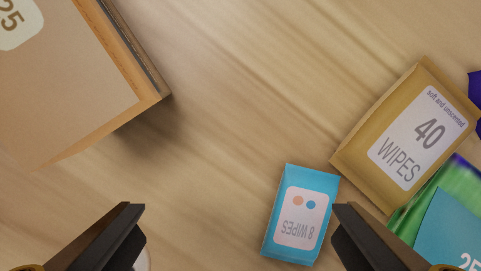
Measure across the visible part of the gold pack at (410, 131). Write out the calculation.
Real size: about 12.9 cm
Opposite edges: (358, 188), (454, 84)
Apparent size = sqrt((454 - 358)^2 + (188 - 84)^2) = 142 px
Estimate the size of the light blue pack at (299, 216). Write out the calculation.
Real size: about 9.2 cm
Opposite edges: (287, 261), (313, 169)
Apparent size = sqrt((313 - 287)^2 + (261 - 169)^2) = 96 px
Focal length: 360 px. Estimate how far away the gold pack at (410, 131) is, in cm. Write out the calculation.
Depth = focal length * real size / apparent size = 360 * 12.9 / 142 = 32.7 cm
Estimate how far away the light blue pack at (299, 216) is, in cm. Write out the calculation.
Depth = focal length * real size / apparent size = 360 * 9.2 / 96 = 34.5 cm
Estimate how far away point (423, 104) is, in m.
0.319
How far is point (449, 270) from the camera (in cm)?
10.2
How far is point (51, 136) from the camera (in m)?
0.185
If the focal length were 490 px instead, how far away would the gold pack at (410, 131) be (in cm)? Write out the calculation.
Depth = focal length * real size / apparent size = 490 * 12.9 / 142 = 44.5 cm
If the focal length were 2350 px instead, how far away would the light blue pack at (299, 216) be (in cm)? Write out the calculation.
Depth = focal length * real size / apparent size = 2350 * 9.2 / 96 = 225.2 cm
